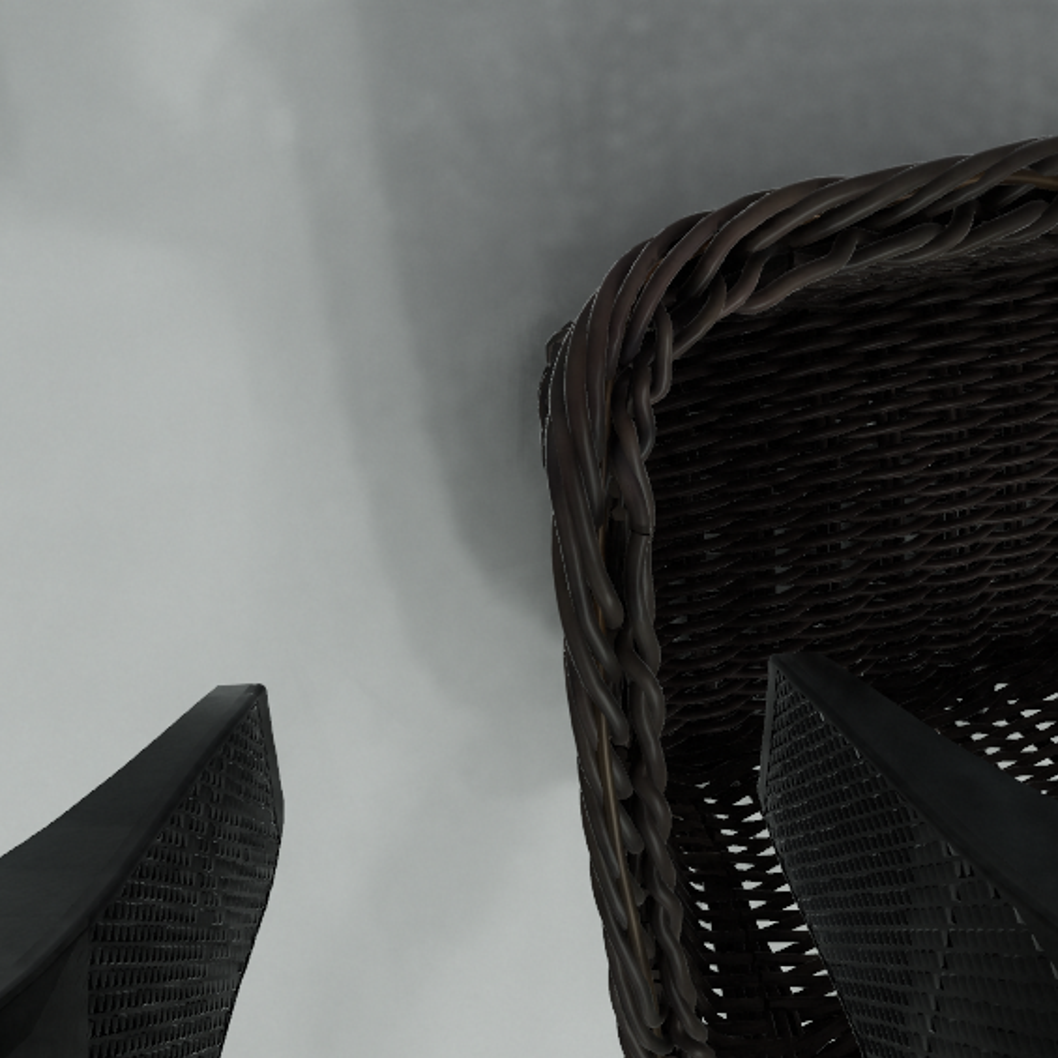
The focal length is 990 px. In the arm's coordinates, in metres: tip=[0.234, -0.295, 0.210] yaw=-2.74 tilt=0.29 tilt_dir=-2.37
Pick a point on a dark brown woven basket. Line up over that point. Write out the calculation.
Dark brown woven basket: pixel (1002, 229)
Spot straight below the gripper: (362, 485)
Offset right in the image ≈ 0.089 m
Offset up in the image ≈ 0.057 m
Image right, in the arm's axes = (cos(yaw), sin(yaw)) = (cos(-2.74), sin(-2.74)) = (-0.920, -0.391)
Image up, in the arm's axes = (-sin(yaw), cos(yaw)) = (0.391, -0.920)
Move = offset right × image right + offset up × image up = 0.089 × (-0.920, -0.391) + 0.057 × (0.391, -0.920) = (-0.060, -0.087) m
Target = tip + move = (0.234, -0.295) + (-0.060, -0.087) = (0.174, -0.382) m
Length of the move = √((-0.060)² + (-0.087)²) = 0.106 m
Lined up already (within 0.02 m)? 0.106 ≥ 0.02, so no
